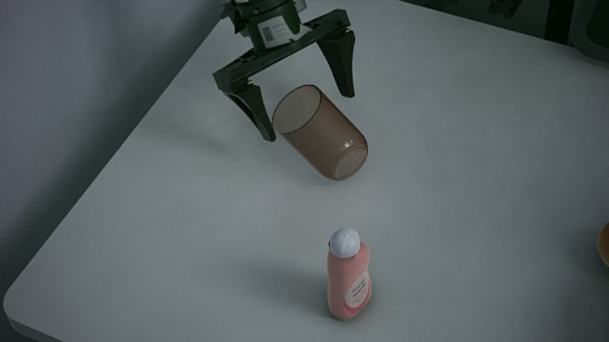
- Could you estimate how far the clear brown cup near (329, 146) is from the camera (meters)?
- Around 1.13 metres.
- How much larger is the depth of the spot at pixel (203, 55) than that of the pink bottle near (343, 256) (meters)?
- Roughly 0.34 metres farther from the camera.
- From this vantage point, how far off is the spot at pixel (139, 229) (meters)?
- That's 1.15 metres.
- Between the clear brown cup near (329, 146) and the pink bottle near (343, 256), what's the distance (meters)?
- The distance is about 0.18 metres.
